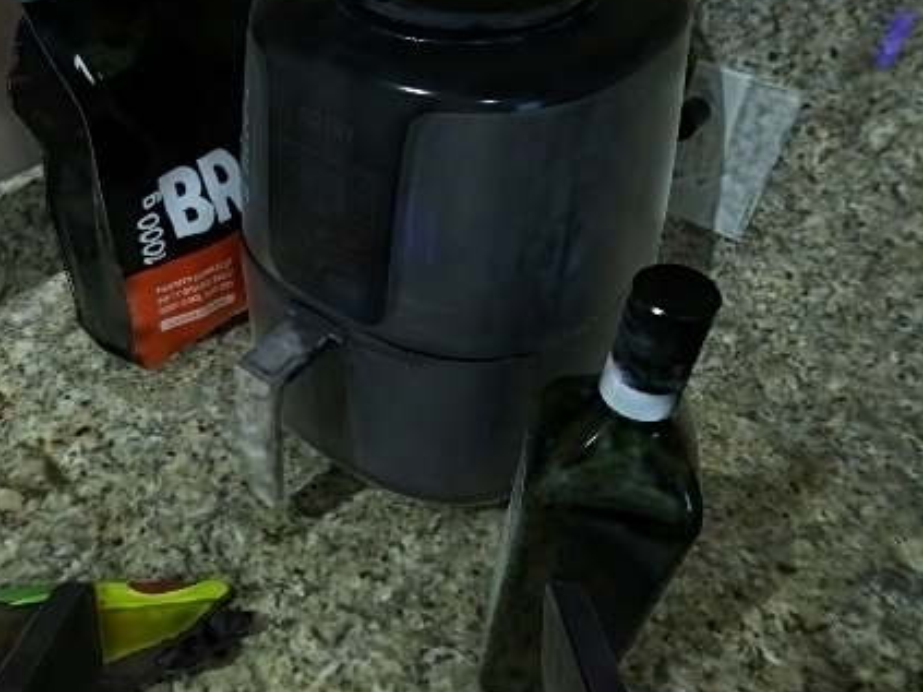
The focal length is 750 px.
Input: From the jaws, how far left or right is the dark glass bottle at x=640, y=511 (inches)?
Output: 4.6 right
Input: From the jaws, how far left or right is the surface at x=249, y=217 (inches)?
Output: 2.6 left
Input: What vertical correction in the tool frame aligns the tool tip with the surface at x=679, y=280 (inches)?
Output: 1.7 up
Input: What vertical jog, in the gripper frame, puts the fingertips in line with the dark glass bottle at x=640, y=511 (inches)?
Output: 2.1 down
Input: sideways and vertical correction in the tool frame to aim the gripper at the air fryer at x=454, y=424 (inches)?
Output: 2.4 right / 3.1 down
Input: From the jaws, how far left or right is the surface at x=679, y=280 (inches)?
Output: 4.7 right
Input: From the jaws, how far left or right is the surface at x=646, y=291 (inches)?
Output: 4.2 right
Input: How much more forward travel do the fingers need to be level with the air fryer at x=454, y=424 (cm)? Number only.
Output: 29.8
